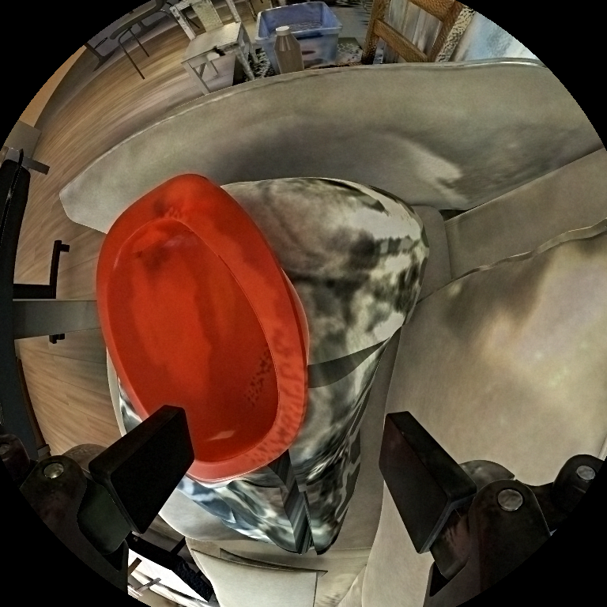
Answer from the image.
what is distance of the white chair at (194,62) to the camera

0.532 metres.

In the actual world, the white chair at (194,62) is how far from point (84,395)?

1.915 metres.

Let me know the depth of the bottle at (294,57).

0.312 metres.

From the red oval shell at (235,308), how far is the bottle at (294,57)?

0.561 metres.

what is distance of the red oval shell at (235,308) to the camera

0.219 metres.

